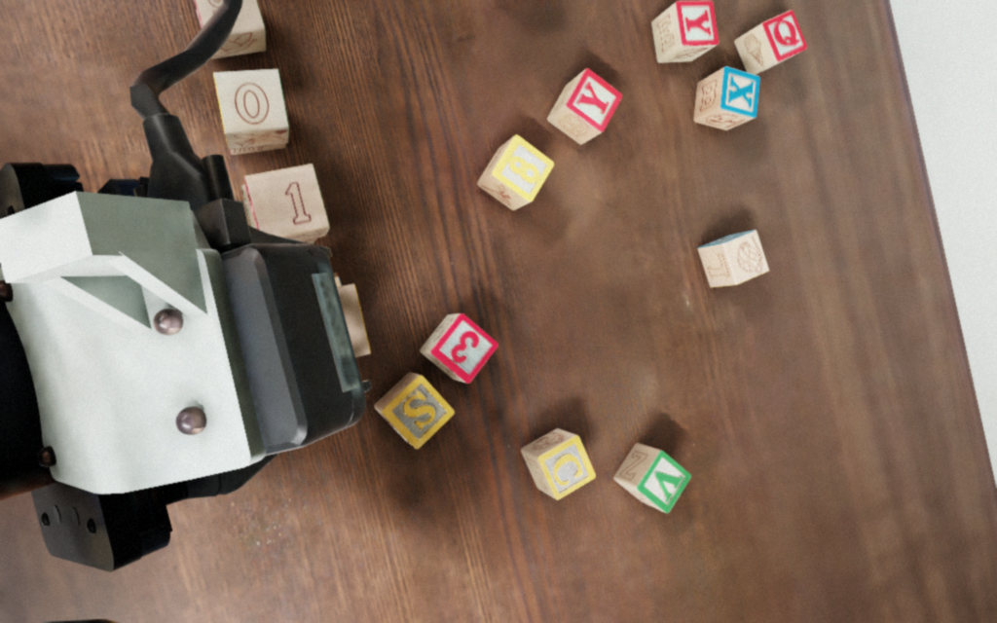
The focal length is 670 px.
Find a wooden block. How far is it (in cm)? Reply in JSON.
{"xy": [737, 261], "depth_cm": 44.3}
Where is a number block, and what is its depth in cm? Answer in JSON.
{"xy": [444, 347], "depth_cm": 37.8}
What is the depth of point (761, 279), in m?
0.486
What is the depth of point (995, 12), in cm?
46.6
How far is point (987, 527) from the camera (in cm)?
55.2
